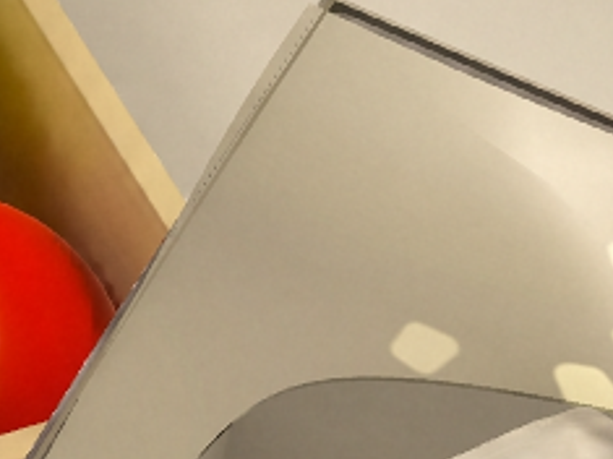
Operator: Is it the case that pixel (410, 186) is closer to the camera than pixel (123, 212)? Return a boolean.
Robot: true
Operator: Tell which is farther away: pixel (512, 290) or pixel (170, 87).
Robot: pixel (170, 87)
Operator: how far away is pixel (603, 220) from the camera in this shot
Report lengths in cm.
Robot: 30.0 cm
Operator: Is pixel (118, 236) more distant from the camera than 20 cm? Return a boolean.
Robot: true
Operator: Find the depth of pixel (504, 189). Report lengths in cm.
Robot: 30.1 cm
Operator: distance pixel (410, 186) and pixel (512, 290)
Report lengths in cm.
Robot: 1.2 cm
